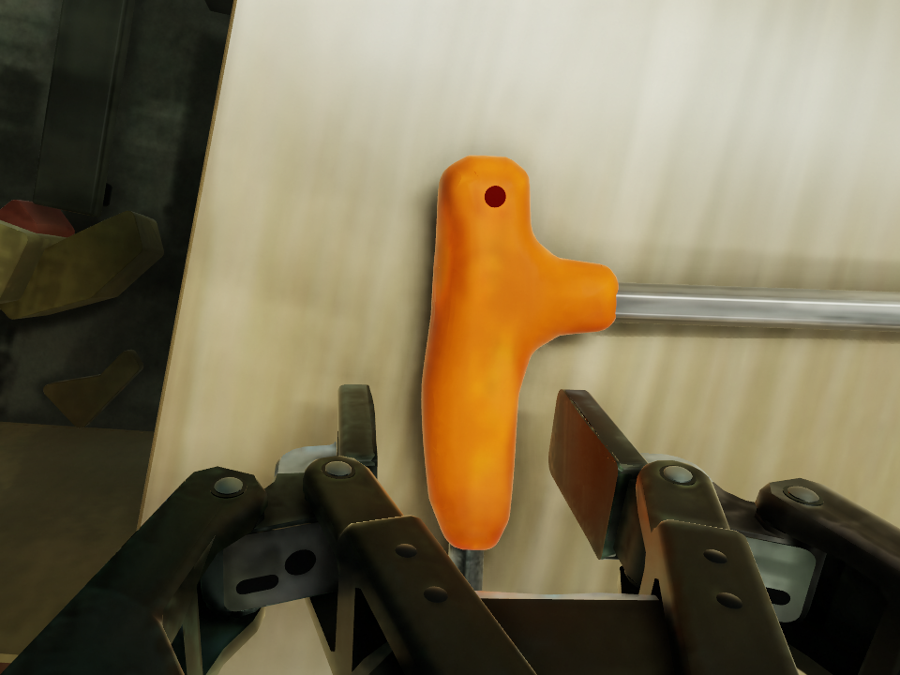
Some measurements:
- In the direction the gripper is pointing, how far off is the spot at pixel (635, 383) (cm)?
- 1.9 centimeters
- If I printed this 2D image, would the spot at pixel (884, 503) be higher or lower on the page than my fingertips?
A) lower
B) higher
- A
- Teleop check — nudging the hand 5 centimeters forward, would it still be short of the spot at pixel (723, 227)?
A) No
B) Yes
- A
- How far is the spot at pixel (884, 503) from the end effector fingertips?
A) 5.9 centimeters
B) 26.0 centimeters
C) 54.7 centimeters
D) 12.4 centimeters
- D
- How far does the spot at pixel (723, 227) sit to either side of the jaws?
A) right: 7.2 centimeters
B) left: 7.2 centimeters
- A
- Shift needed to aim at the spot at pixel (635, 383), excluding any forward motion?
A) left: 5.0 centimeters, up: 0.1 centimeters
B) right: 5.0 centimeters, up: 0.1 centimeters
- B
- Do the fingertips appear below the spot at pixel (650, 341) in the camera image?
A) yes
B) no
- A
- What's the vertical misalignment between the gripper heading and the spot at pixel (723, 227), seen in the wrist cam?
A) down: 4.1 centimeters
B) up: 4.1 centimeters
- B
